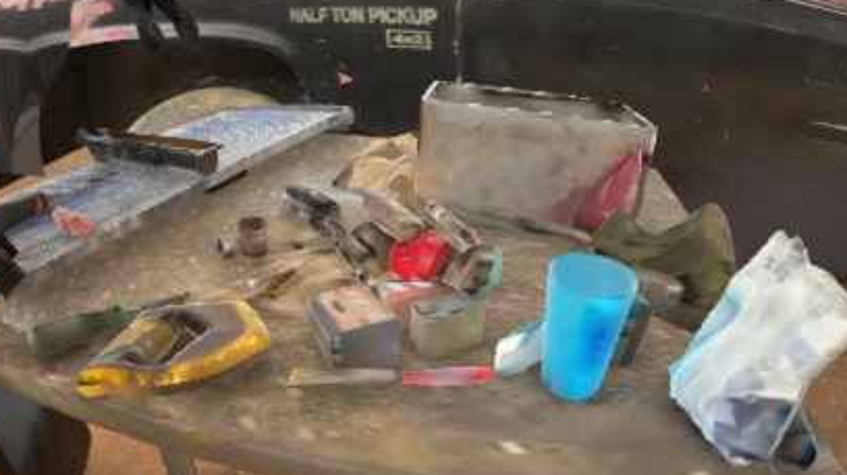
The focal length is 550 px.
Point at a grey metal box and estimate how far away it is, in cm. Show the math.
Pixel: (513, 137)
Edges: (417, 149), (647, 175)
Span in pixels = sqrt((647 - 417)**2 + (175 - 149)**2) = 231 px
Actual span ~ 28.6 cm
Depth = focal length * actual span / span in pixels = 550 * 28.6 / 231 = 68.1 cm
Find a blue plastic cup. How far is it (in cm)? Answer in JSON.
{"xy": [588, 343], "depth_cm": 38.4}
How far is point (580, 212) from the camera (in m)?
0.672
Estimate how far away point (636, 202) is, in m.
0.663
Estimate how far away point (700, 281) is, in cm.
52.5
